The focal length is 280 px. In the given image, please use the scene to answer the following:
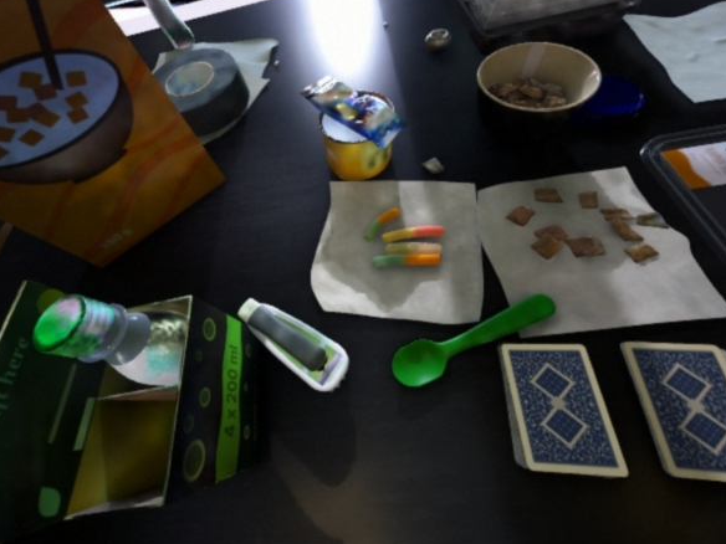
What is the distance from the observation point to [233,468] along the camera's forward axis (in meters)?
0.19

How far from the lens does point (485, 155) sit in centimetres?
35.4

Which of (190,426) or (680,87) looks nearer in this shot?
(190,426)

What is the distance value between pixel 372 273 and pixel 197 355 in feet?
0.58

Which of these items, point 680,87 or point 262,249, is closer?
point 262,249

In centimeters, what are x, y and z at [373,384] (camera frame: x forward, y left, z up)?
(25.6, -0.5, -9.7)

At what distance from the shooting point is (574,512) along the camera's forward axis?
220 mm

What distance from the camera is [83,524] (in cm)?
22.0

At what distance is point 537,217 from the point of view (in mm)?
312

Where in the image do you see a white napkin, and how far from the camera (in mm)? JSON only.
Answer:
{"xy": [663, 298], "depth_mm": 273}

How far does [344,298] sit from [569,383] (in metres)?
0.19

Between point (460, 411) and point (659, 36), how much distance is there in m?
0.55

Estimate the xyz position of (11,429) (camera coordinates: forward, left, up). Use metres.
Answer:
(0.112, 0.158, -0.070)

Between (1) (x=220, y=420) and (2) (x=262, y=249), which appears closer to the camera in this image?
(1) (x=220, y=420)

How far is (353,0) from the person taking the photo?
536mm

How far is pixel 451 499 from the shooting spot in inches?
8.79

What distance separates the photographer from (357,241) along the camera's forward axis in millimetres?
312

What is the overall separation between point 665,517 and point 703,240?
234 millimetres
